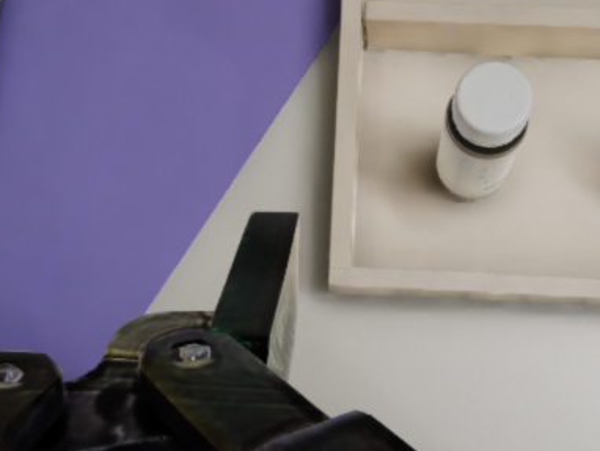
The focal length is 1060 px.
1. For this image, is the camera closer to point <131, 274> or not, when compared with point <511, 154>?
no
2. Determine the distance from point <511, 154> to point <88, 29>. Measure in millimetres.
166 millimetres
3. Give the depth of point <88, 29> relative to the camera. Measure in millimetres.
384 millimetres
4. Tell me whether point <159, 84> is closer to the camera than point <475, 142>.
no
5. What's the distance to point <362, 409> from the camera position (millimetres)?
351 millimetres
6. please estimate depth for point <80, 101>
Measure in millimetres.
378 millimetres
